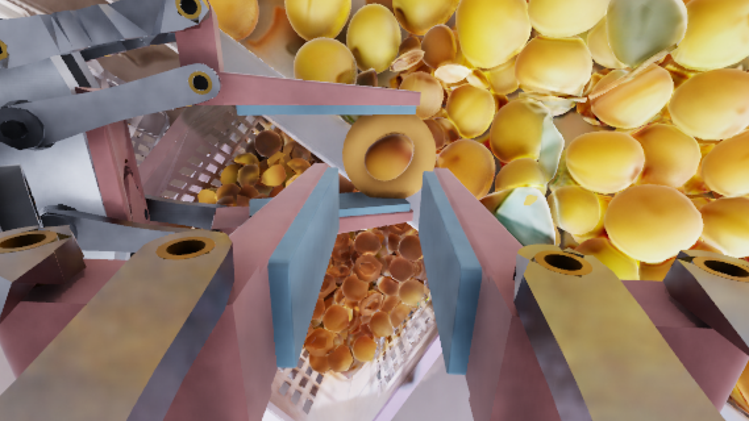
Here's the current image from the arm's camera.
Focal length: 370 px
**fingertips to the apricot near (375,32), forward component along the gripper's pointing direction only, in cm? Roughly is fine.**
13

**how much further does the gripper need to advance to be level with the surface at (385,300)
(Unit: cm) Roughly is fine.**
32

**How far past the fingertips, in the pointing direction, is the surface at (420,57), in cm? Roughly is fine.**
13

**aim check on the apricot near (375,32), tolerance 4 centimeters
True or false?**
False

